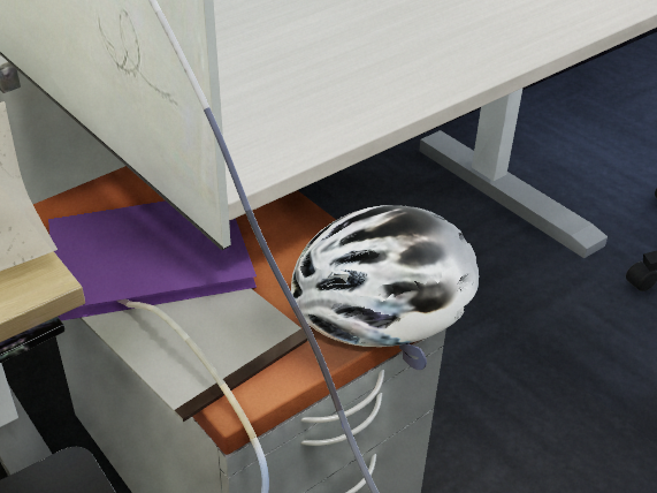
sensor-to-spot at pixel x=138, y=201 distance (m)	1.4
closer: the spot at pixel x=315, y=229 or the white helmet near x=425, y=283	white helmet near x=425, y=283
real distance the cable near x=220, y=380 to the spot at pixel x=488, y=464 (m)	0.8
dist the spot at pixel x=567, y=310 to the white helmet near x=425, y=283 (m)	1.0
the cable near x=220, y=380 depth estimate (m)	1.1
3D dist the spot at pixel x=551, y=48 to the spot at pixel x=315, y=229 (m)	0.5
